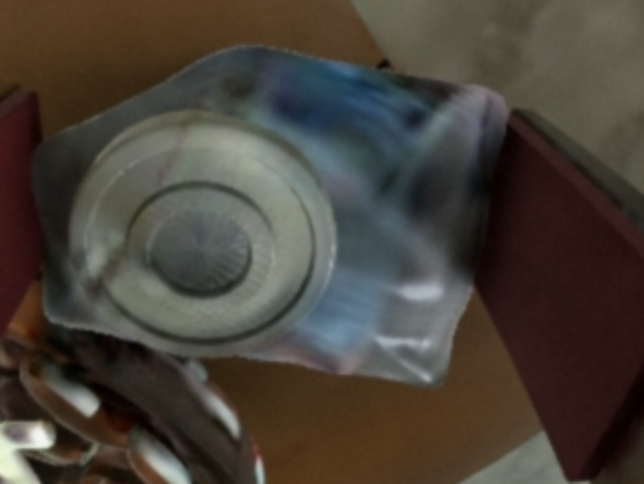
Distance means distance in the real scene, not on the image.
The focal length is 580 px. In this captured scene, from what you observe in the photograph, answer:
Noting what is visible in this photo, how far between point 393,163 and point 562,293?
25mm

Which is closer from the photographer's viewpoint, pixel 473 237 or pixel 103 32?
pixel 473 237

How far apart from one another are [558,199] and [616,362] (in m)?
0.019

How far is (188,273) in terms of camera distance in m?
0.070

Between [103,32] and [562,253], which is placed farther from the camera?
[103,32]

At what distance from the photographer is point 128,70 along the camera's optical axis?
0.442 feet

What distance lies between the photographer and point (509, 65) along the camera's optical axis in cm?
14.2

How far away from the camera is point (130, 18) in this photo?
0.420ft

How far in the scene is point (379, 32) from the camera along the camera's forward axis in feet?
0.443

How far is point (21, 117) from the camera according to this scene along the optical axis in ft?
0.201

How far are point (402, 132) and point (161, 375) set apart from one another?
3.18 inches

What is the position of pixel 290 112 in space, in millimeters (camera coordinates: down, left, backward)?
(-14, 3, -63)

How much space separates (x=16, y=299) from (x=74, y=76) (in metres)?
0.090

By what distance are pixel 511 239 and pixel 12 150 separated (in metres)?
0.061

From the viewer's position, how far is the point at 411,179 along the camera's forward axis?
0.069 metres

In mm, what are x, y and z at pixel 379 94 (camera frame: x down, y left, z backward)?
(-17, -7, -65)

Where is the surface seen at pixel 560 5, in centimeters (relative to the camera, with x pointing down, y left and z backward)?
(-6.0, -6.4, -13.4)

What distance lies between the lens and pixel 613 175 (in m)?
0.057

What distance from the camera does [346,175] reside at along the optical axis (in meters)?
0.068

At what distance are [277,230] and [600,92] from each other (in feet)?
0.405
